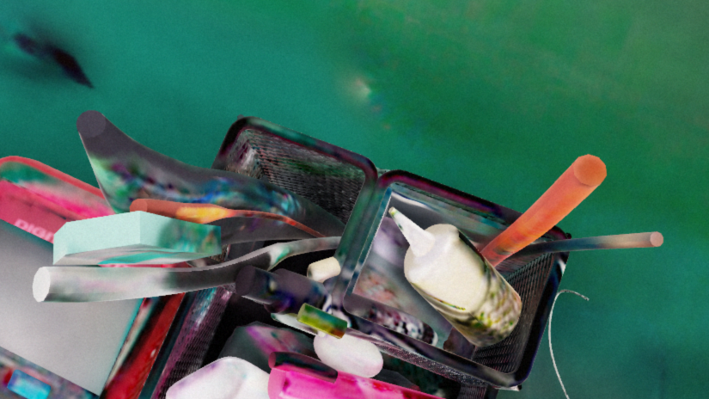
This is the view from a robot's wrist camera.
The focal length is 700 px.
How far from the camera would you say the pink pen @ (318, 389) is in meters? Leave out the unit. -> 0.220
How much distance separates the camera from the orange rod @ (548, 217) in meters? Leave out the unit. -> 0.163
What's the camera's distance to the cream bottle @ (477, 314) in meters? Leave out the unit. -> 0.203
Next: the surface at (603, 289) or the thin rod @ (609, 242), which is closer to the camera? -> thin rod @ (609, 242)
At what distance from the camera does the surface at (611, 127) appear in meters? Leave out the unit. -> 0.302
Is distance camera to the surface at (187, 385) smaller than 0.3 m? -> Yes
In three-dimensional space, how far apart are the thin rod @ (609, 242) and the pink pen @ (318, 389) in meters? Leave out the unit. -> 0.104
